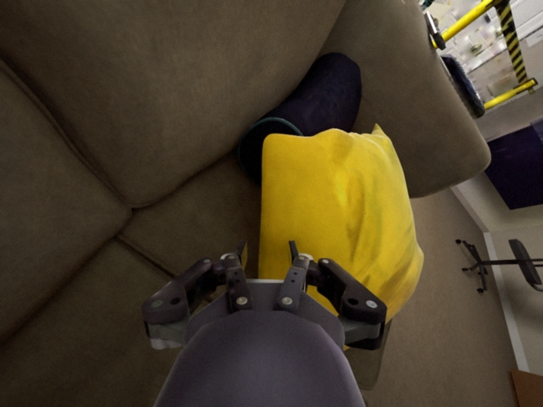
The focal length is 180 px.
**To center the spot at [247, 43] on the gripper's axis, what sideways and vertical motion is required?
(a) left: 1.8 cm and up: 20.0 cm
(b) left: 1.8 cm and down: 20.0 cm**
a

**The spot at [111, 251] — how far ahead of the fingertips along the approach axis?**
2.1 cm

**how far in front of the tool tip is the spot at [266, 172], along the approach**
2.0 cm

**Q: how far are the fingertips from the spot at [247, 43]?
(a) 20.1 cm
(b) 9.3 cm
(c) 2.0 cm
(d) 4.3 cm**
a

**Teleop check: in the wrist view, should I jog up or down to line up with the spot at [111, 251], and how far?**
down: 1.5 cm

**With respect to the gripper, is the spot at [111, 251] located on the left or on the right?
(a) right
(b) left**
b

